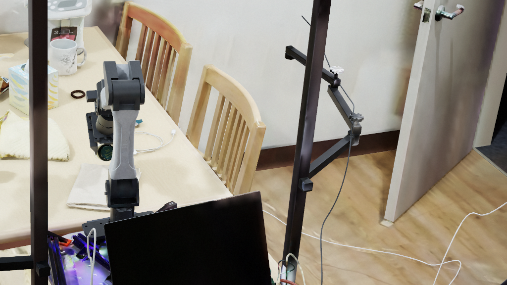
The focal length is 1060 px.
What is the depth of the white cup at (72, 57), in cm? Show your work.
Physical size ≈ 13.6 cm
Endpoints: (49, 57), (86, 57)
Size in the image = 86 − 49 = 37 px
Distance = focal length × physical size / size in the image = 1060 × 13.6 / 37 = 389.6 cm
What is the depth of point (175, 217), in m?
2.298
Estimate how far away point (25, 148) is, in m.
3.136
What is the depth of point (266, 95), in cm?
457.6
